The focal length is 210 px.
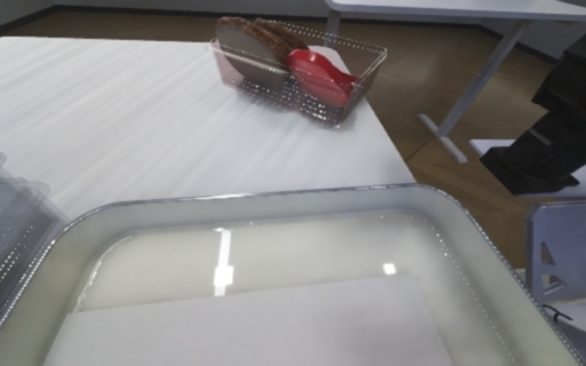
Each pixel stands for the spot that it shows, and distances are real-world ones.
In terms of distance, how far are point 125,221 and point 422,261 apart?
8.06 inches

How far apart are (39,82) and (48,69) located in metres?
0.043

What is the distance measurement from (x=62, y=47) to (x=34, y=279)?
0.441 metres

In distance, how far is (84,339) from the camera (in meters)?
0.108

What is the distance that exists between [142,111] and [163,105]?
0.90 inches

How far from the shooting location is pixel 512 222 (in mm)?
1175

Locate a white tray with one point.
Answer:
(105, 253)

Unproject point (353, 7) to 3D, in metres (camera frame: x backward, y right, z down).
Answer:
(-0.704, 0.202, -0.589)

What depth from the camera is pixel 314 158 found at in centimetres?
21.0

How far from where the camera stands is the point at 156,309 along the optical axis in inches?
4.63

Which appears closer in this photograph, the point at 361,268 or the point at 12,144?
the point at 361,268

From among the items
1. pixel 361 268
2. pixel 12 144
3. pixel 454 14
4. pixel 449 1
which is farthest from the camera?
pixel 449 1

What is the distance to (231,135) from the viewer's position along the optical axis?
0.225 m

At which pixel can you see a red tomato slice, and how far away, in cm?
[298,58], 20.6 cm

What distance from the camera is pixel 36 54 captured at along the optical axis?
32.4cm

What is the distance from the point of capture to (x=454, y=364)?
112 mm

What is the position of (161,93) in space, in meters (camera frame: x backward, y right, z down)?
(-0.272, -0.170, -0.116)

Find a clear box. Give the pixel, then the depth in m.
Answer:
(308, 102), 0.235 m

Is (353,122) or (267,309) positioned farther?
(353,122)

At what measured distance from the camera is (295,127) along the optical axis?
24.1cm
